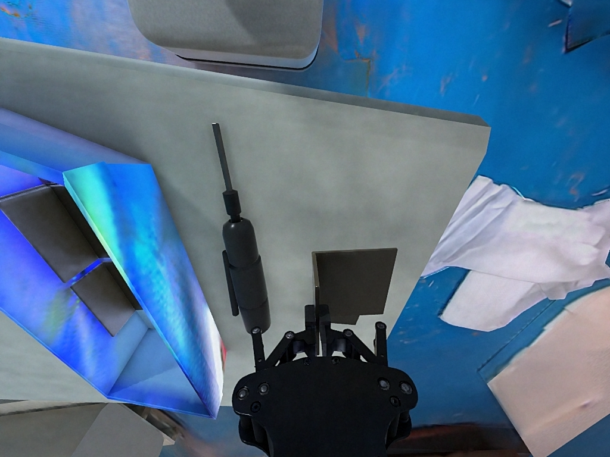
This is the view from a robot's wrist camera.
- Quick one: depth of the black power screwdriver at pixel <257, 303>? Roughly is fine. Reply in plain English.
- About 24 cm from the camera.
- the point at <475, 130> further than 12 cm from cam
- Yes
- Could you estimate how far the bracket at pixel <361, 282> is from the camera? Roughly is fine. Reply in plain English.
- About 19 cm from the camera.
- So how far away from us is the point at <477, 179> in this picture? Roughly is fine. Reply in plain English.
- Its depth is about 102 cm.
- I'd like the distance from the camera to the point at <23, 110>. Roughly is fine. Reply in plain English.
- The point at <23, 110> sits about 17 cm away.
